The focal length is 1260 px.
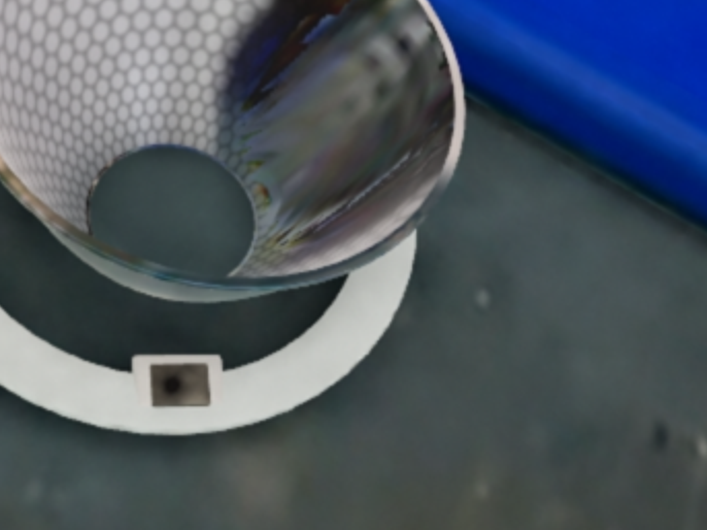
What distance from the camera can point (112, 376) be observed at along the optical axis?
194 mm

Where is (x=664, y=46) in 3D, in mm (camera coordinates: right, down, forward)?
(61, -43, 245)

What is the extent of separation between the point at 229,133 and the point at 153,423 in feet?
0.197

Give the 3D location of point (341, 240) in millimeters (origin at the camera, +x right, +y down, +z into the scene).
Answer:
(-2, -4, 200)

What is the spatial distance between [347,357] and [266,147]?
0.044 m

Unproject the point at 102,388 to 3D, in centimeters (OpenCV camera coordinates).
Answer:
(-3.8, 1.9, 19.3)

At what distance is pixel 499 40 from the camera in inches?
9.29

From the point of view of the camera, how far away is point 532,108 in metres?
0.245

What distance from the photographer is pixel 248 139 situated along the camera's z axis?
0.746ft

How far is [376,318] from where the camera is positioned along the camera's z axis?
212mm

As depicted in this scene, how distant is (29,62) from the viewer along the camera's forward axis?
0.199 metres

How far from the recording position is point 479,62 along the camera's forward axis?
0.795 ft

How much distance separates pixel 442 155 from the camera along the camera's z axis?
189 mm

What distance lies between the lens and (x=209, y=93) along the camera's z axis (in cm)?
22.5
